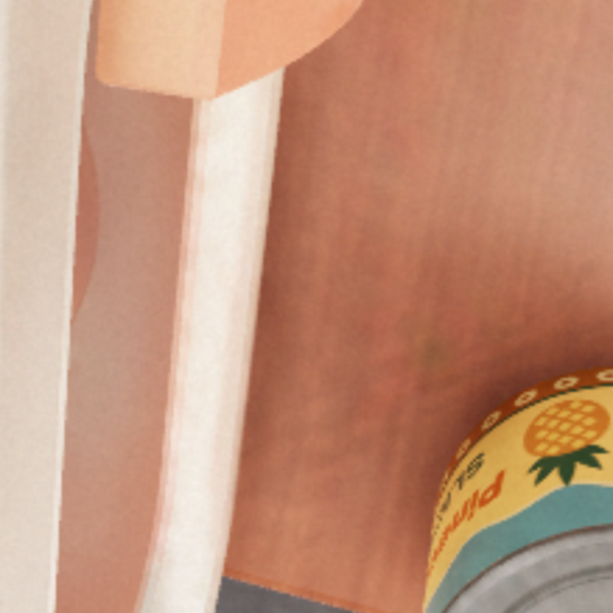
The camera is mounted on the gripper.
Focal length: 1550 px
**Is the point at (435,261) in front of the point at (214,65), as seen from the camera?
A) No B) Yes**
A

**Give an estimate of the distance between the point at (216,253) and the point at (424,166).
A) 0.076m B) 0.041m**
B

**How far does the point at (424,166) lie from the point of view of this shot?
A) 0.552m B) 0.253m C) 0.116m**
B

